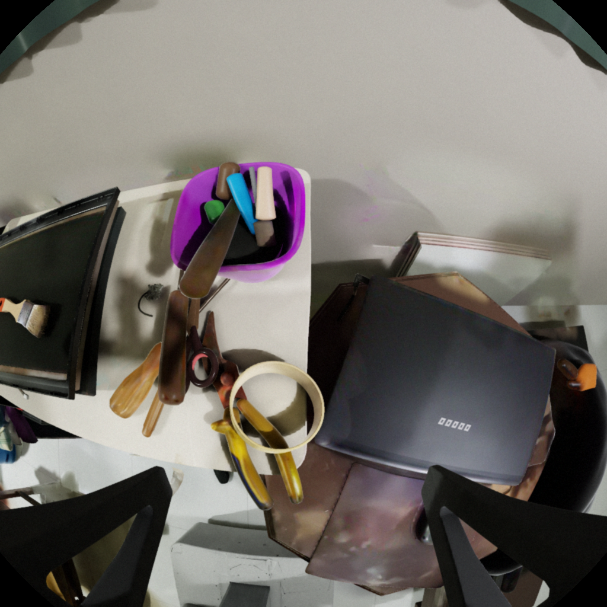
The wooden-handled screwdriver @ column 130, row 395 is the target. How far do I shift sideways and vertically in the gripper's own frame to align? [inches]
The sideways and vertical offset from the gripper's axis to the wooden-handled screwdriver @ column 130, row 395 is 7.0 inches left and 2.4 inches down.
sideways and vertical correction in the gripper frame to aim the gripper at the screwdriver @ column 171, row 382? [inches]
To line the gripper up with the screwdriver @ column 171, row 382 in its own frame, it should move 4.6 inches left and 1.3 inches down.
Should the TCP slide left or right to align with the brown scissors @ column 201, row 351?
Confirmed: left.
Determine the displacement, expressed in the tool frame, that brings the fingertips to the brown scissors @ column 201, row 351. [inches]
Move 3.9 inches left, 0.6 inches down and 7.1 inches forward.
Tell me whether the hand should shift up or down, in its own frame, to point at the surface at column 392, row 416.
For pointing at the surface at column 392, row 416, the required vertical shift in the gripper's frame is down.
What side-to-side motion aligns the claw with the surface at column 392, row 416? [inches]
4.3 inches right, more or less.
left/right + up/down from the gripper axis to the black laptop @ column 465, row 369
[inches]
It's 8.3 inches right and 2.3 inches down.
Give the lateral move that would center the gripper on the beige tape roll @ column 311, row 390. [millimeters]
11 millimeters right, more or less.
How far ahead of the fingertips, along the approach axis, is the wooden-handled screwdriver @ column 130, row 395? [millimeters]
152 millimeters along the approach axis.
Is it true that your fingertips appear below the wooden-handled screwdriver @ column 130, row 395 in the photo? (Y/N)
Y.
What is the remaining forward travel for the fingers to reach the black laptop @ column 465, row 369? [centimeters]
The black laptop @ column 465, row 369: 21.8 centimeters.
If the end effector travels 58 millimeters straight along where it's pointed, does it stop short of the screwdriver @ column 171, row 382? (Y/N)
Y.
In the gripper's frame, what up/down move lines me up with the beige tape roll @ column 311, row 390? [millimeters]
It's 48 millimeters down.
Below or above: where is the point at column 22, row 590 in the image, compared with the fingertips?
The point at column 22, row 590 appears below the fingertips in the image.
